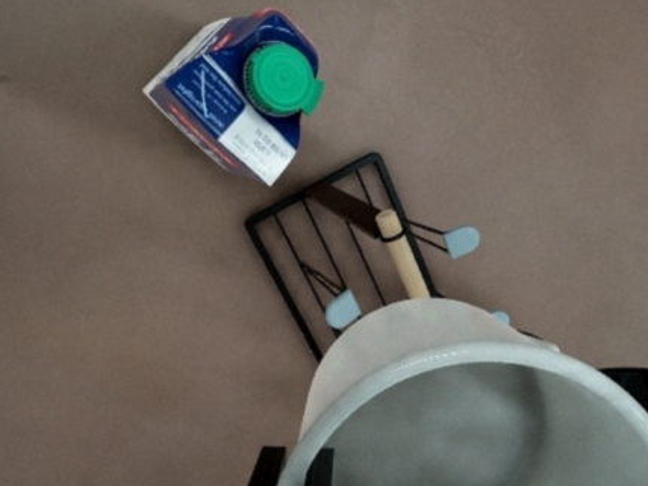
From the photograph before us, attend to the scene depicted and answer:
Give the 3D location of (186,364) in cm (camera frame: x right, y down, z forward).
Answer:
(-11.8, 10.6, 50.8)

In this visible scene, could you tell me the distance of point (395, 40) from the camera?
0.493 m

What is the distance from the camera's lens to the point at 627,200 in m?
0.616

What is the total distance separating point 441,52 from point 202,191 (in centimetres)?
24.2

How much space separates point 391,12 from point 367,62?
0.046 metres

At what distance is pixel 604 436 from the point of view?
14.7 centimetres

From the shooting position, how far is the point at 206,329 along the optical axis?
1.659ft

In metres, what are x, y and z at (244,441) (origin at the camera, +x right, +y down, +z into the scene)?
(-0.073, 0.186, 0.544)

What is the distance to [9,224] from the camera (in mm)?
440

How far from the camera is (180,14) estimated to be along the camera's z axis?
439 mm

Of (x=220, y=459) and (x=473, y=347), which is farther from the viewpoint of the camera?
(x=220, y=459)

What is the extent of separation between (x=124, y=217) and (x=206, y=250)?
0.225 feet

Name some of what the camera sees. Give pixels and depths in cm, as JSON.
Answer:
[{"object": "black rack", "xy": [401, 246], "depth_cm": 34.0}]

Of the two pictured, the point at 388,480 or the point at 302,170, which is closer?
the point at 388,480

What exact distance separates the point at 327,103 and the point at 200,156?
0.115m

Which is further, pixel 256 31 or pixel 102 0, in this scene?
pixel 102 0

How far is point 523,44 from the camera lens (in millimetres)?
530

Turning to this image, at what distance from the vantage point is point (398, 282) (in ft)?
1.813
